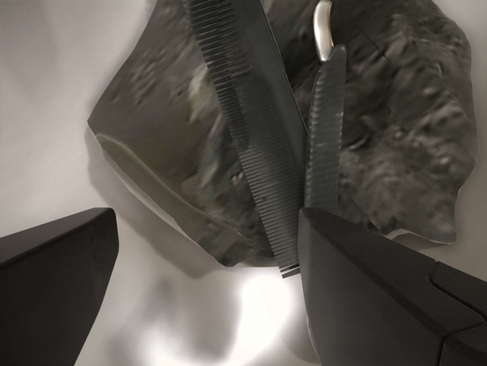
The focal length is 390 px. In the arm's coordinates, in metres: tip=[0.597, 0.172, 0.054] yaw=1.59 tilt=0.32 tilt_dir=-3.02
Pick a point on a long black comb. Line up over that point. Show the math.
Long black comb: pixel (259, 102)
Spot straight below the gripper: (233, 202)
Gap right in the picture ≈ 0.012 m
Gap up in the picture ≈ 0.044 m
Picture right, in the arm's axes = (cos(yaw), sin(yaw)) = (cos(1.59), sin(1.59)) = (-0.019, 1.000)
Picture up, in the arm's axes = (-sin(yaw), cos(yaw)) = (-1.000, -0.019)
Move = gap right · picture right + gap up · picture up = 0.012 · (-0.019, 1.000) + 0.044 · (-1.000, -0.019) = (-0.044, 0.011) m
New position = tip + move = (0.597, 0.172) + (-0.044, 0.011) = (0.553, 0.183) m
Distance to move = √((-0.044)² + 0.011²) = 0.045 m
Lined up before the move (within 0.02 m)? 0.045 ≥ 0.02, so no
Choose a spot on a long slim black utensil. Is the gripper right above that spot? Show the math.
Long slim black utensil: pixel (329, 146)
Spot straight below the gripper: (233, 202)
Gap right in the picture ≈ 0.040 m
Gap up in the picture ≈ 0.025 m
Picture right, in the arm's axes = (cos(yaw), sin(yaw)) = (cos(1.59), sin(1.59)) = (-0.019, 1.000)
Picture up, in the arm's axes = (-sin(yaw), cos(yaw)) = (-1.000, -0.019)
Move = gap right · picture right + gap up · picture up = 0.040 · (-0.019, 1.000) + 0.025 · (-1.000, -0.019) = (-0.026, 0.040) m
New position = tip + move = (0.597, 0.172) + (-0.026, 0.040) = (0.571, 0.212) m
Distance to move = √((-0.026)² + 0.040²) = 0.048 m
Lined up (within 0.02 m)? 0.048 ≥ 0.02, so no
